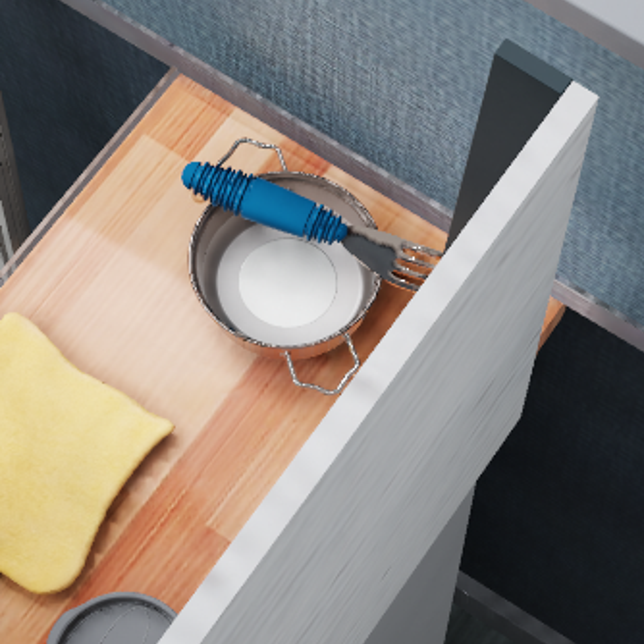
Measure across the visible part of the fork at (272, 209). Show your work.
Physical span ~ 12.4 cm
Edge pixels: (181, 172), (401, 262)
Span in the image = sqrt((401 - 181)**2 + (262 - 172)**2) = 238 px
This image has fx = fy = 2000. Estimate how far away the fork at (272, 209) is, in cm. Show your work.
Depth = focal length * physical span / span in the image = 2000 * 12.4 / 238 = 104.2 cm
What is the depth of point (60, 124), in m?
1.351
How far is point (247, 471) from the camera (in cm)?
103.6
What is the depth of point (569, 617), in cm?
165.3
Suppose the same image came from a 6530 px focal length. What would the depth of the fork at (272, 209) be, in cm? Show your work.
Depth = focal length * physical span / span in the image = 6530 * 12.4 / 238 = 340.2 cm
